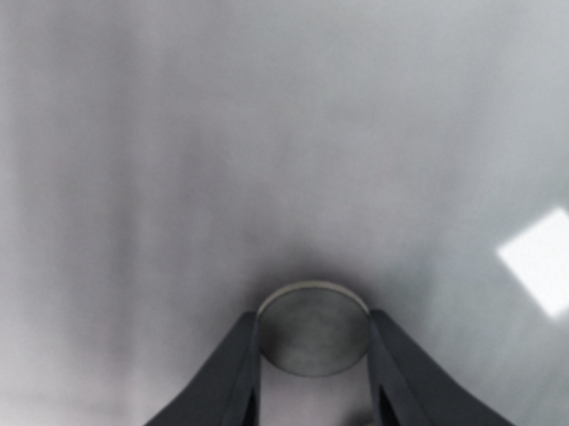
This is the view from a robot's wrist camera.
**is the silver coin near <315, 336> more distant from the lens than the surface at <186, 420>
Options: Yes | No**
Yes

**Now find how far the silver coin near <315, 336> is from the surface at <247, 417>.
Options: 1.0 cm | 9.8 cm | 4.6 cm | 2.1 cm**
2.1 cm

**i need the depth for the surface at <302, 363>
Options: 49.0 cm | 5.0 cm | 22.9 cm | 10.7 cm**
10.7 cm

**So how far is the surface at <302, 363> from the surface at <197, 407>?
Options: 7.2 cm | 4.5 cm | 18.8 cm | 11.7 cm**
4.5 cm

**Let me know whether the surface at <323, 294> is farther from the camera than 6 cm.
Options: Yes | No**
Yes

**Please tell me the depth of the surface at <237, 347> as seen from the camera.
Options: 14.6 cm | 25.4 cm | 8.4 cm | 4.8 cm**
8.4 cm

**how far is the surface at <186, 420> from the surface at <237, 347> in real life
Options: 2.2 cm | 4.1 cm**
2.2 cm

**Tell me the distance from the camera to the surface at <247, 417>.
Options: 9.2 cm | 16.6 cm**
9.2 cm

